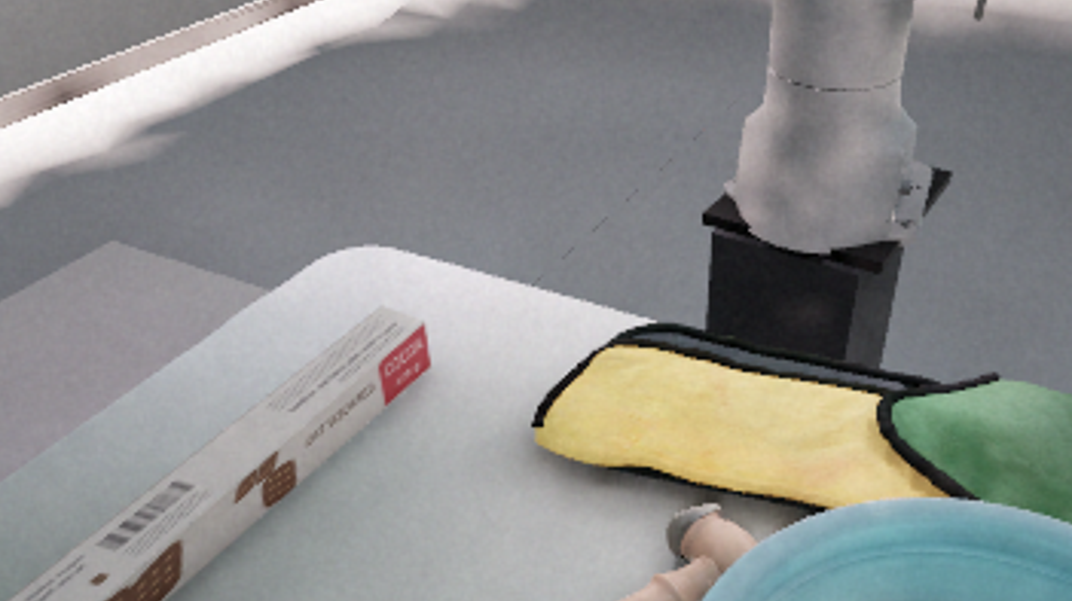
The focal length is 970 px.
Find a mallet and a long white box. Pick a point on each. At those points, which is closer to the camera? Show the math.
Mallet: pixel (716, 544), depth ≈ 52.6 cm
Long white box: pixel (288, 425), depth ≈ 58.7 cm
Comparison: 52.6 < 58.7
Closer: mallet
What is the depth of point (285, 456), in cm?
58.7
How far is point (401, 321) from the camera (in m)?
0.677
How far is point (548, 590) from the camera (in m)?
0.545
